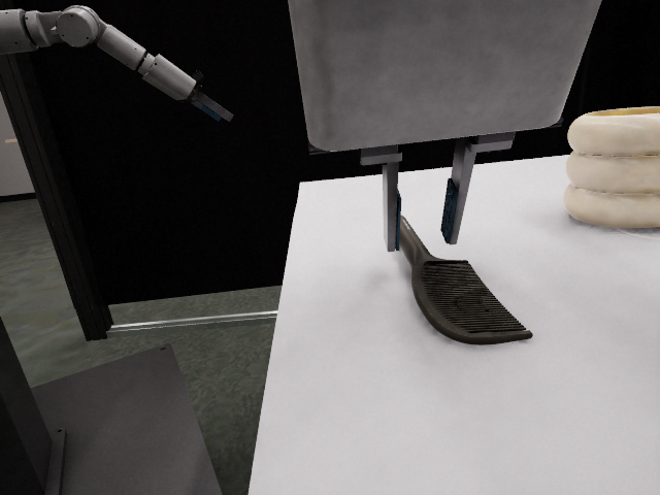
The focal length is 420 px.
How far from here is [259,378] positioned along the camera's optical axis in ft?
4.203

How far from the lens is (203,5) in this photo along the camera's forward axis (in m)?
1.349

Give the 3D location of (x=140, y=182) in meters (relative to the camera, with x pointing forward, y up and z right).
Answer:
(1.507, 0.233, -0.673)

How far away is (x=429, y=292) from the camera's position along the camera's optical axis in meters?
0.285

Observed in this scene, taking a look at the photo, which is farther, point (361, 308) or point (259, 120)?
point (259, 120)

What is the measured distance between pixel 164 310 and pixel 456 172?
1731mm

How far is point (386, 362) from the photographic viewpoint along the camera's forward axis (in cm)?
23.0

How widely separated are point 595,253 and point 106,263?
1.633 m

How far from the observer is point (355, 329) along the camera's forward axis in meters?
0.266

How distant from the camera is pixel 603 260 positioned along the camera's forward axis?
325 millimetres

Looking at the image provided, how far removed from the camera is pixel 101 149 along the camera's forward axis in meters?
1.472

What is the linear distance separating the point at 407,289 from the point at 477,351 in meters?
0.089

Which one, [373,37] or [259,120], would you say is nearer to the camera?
[373,37]

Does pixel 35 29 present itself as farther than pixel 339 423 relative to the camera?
Yes

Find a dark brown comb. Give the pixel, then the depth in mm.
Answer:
(442, 294), 282 mm

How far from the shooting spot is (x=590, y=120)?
378 mm

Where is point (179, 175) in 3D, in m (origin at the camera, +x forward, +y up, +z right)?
(1.506, 0.255, -0.533)

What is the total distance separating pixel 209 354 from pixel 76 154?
0.822 m
